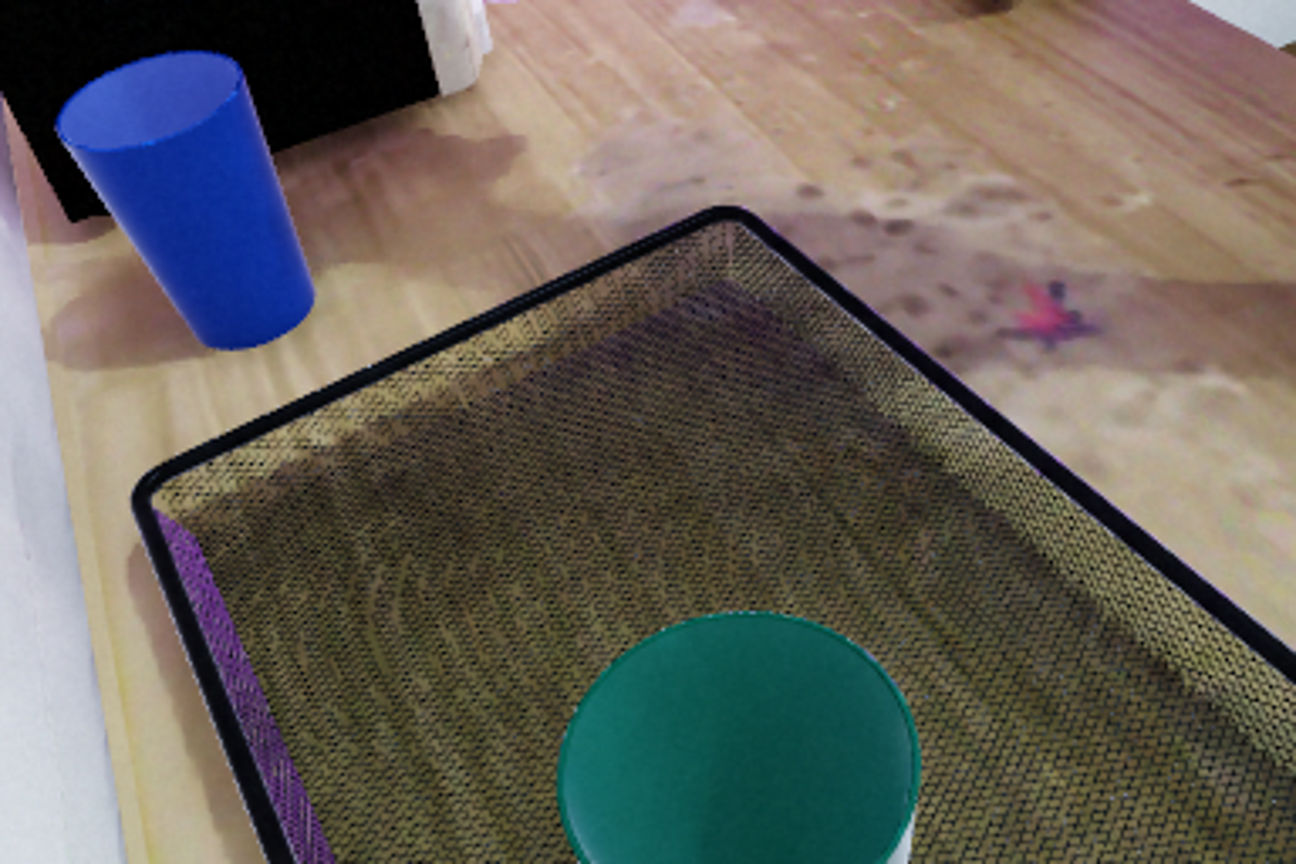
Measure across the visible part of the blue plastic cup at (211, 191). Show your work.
Actual size ≈ 6.8 cm
Endpoints: (132, 246), (269, 152)
Size in the image = √((269 - 132)² + (246 - 152)²) = 166 px
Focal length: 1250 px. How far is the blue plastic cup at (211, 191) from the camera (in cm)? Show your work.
Depth = focal length × actual size / size in the image = 1250 × 6.8 / 166 = 51.2 cm
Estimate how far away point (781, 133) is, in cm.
62.7
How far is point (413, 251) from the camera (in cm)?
59.7
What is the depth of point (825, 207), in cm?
57.9
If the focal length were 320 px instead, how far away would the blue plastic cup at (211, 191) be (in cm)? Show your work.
Depth = focal length × actual size / size in the image = 320 × 6.8 / 166 = 13.1 cm
